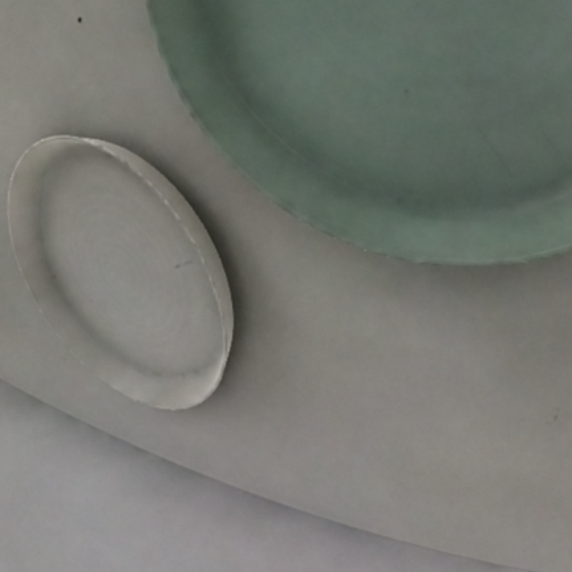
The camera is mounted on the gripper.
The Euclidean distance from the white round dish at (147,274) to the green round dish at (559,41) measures 24 centimeters.
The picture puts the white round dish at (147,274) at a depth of 28 centimeters.
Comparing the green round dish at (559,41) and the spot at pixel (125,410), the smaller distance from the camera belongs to the green round dish at (559,41).
